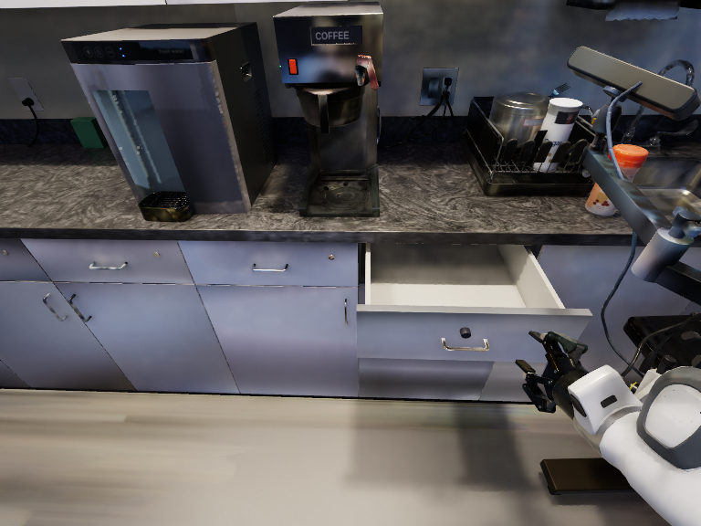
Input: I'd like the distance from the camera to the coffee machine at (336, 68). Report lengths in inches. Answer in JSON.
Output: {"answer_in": 26.7}
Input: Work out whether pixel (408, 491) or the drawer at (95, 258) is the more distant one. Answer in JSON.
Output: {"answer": "pixel (408, 491)"}
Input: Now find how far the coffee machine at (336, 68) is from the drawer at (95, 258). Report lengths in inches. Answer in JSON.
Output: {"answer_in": 34.3}
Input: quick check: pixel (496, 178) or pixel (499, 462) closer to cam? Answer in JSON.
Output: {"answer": "pixel (496, 178)"}
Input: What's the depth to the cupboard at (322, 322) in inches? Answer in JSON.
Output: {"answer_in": 43.9}
